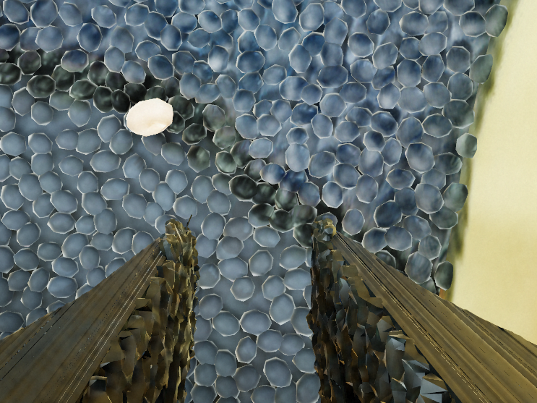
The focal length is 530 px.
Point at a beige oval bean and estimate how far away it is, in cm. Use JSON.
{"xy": [149, 124], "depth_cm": 16.8}
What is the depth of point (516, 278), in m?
0.129
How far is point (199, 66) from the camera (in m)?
0.182
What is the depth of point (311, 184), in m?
0.167
